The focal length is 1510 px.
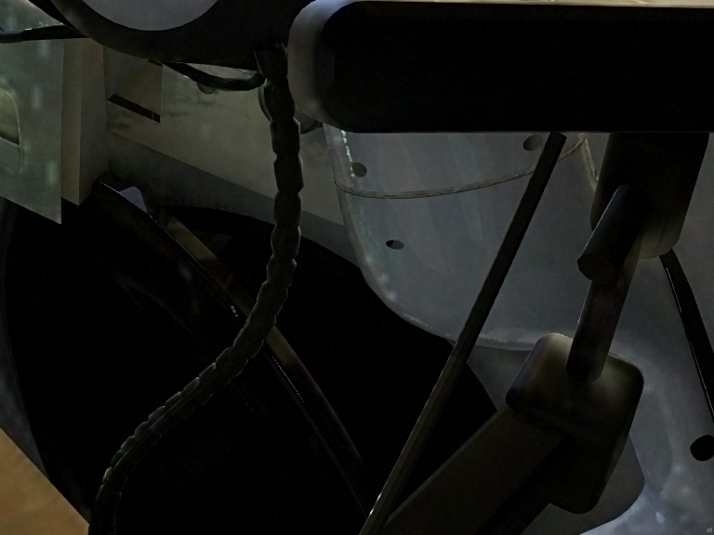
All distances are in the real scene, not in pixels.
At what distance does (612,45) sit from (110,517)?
467 millimetres

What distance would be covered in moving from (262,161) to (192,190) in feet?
0.250

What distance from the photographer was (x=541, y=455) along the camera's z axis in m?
0.387

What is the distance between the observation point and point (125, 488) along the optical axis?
131.4 cm

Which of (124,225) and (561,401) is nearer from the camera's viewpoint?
(561,401)

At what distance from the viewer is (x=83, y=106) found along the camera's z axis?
1.011 meters

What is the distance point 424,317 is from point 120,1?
189mm

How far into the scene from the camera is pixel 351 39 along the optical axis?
0.326 metres

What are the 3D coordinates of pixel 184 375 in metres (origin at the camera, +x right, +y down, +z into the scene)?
(-0.127, 0.080, 1.113)

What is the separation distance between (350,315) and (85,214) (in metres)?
0.684

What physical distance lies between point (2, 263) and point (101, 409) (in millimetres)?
151

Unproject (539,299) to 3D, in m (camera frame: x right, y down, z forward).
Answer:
(0.076, 0.013, 0.625)

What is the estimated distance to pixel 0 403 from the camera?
59.08 inches

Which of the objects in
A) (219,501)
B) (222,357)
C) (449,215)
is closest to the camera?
(449,215)

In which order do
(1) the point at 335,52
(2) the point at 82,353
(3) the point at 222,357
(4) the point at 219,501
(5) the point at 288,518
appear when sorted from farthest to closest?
(2) the point at 82,353 → (4) the point at 219,501 → (5) the point at 288,518 → (3) the point at 222,357 → (1) the point at 335,52

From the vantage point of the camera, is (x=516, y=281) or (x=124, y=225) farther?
(x=124, y=225)

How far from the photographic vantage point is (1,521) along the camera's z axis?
34.89 inches

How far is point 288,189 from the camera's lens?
0.589m

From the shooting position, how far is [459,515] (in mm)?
372

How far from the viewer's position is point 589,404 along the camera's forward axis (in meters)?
0.396

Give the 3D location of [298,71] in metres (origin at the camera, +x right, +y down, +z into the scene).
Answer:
(-0.013, -0.045, 0.344)

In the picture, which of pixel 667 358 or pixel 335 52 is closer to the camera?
pixel 335 52

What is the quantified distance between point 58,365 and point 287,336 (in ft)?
1.336
